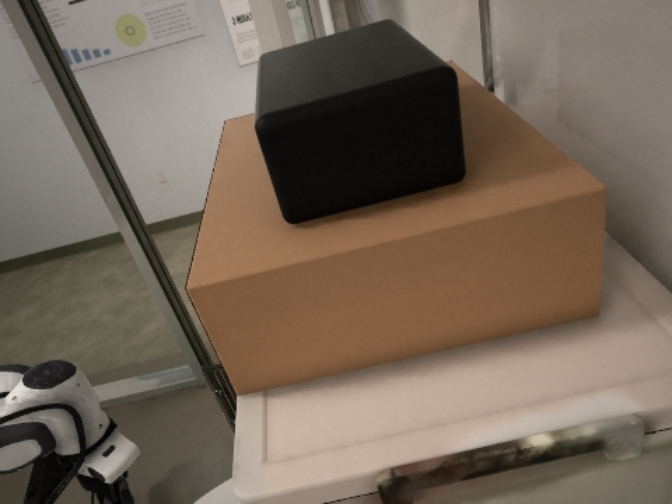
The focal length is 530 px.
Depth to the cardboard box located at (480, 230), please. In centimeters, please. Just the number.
31.1
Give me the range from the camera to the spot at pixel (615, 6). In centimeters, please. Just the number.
35.8
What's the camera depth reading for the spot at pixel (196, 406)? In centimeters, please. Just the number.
251.1
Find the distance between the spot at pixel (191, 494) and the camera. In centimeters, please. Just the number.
212.1
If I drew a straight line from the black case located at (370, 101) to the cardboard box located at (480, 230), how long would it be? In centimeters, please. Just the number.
9.7
